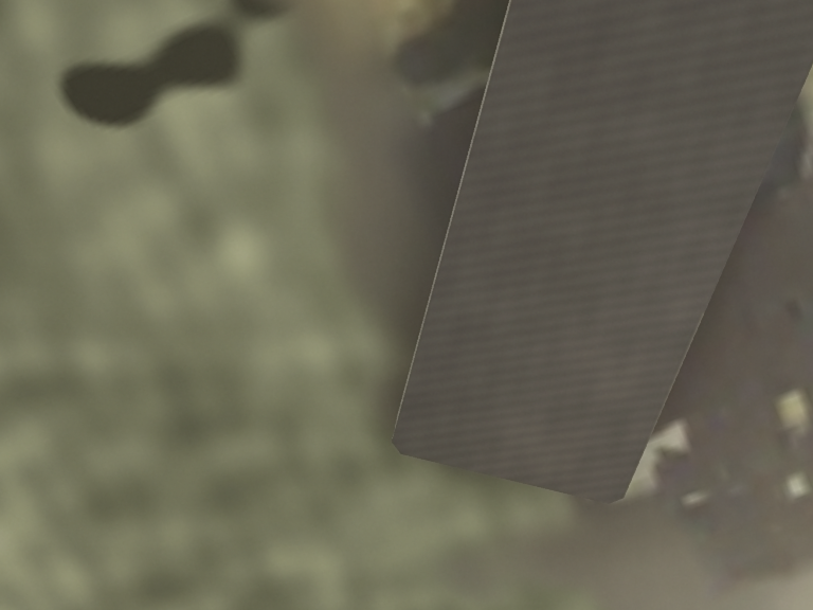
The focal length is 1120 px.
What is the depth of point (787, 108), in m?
0.076
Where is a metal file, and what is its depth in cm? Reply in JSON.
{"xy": [594, 120], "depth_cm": 7.7}
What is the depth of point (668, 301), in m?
0.084
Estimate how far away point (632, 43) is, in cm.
7.4
